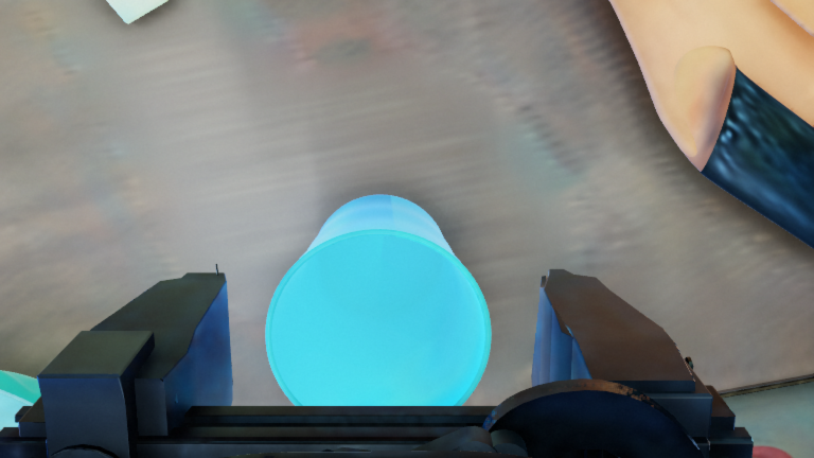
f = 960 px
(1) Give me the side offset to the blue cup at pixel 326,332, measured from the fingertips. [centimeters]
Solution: left 1.4 cm
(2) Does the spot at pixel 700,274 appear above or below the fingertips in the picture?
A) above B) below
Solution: A)
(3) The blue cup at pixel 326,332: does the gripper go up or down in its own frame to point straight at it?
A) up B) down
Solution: B)
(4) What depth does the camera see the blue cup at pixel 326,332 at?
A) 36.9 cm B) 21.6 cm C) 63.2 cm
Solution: B)
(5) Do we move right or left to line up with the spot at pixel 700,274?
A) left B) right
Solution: B)
